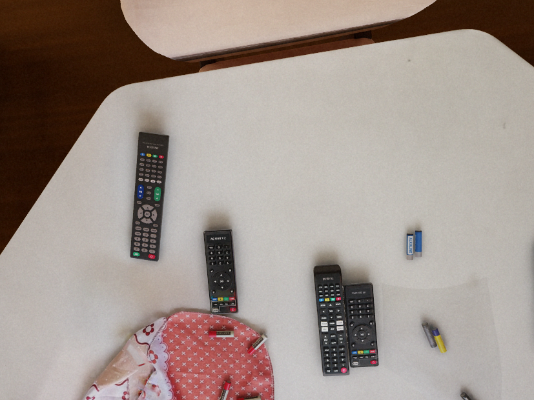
[request] will need to grip the black remote at [331, 277], how wide is it
Answer in centimeters.
[reply] 4.5
[request] What depth does the camera see the long black remote at [154, 164] at (centimeters)?
[reply] 81.1
[request] The black remote at [331, 277] — real length (centimeters)?
[reply] 19.1
